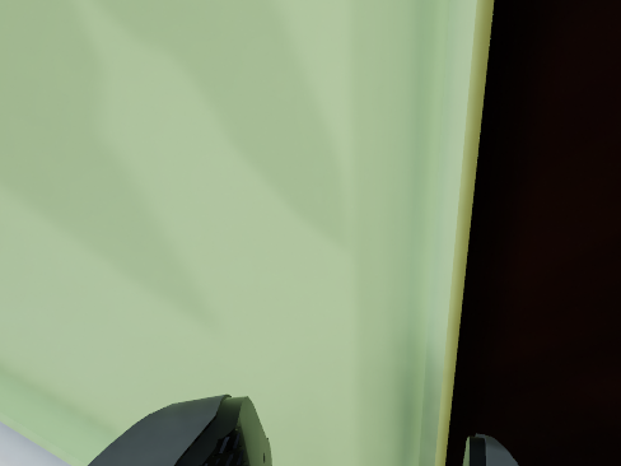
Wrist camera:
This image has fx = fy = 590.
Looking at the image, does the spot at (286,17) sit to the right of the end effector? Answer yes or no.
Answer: no
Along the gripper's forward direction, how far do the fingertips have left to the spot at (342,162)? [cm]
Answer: 3.3
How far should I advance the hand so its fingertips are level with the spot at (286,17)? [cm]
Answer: 3.9
